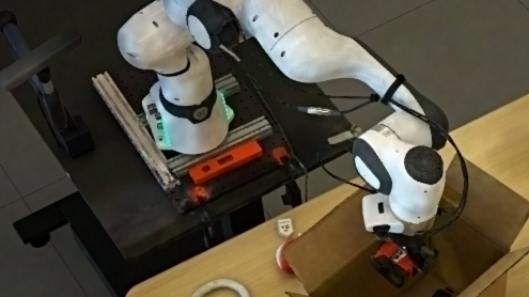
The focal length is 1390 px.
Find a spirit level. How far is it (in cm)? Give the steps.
Position in the image: (231, 161)
Edges: (191, 177), (260, 146)
Span in the image = √((260 − 191)² + (177 − 146)²) = 76 px
Actual span ≈ 16.9 cm
Depth = focal length × actual span ÷ span in the image = 1390 × 16.9 ÷ 76 = 309.1 cm
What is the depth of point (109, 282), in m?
3.95
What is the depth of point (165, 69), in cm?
281.5
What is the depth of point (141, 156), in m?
3.09
